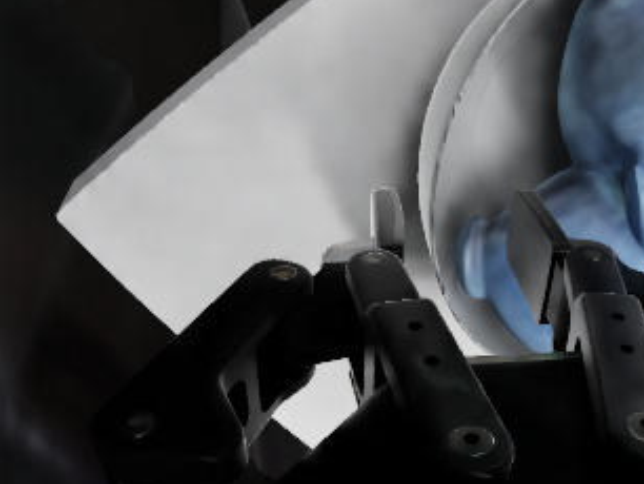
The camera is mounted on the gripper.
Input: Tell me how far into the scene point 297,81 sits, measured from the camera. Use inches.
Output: 8.6 inches
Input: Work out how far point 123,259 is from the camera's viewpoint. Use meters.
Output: 0.241 meters
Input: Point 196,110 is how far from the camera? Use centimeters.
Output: 21.7 centimeters
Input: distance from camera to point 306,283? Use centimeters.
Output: 12.1 centimeters
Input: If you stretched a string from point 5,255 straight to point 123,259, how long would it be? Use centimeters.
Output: 29.7 centimeters
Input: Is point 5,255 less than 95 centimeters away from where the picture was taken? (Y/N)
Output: Y
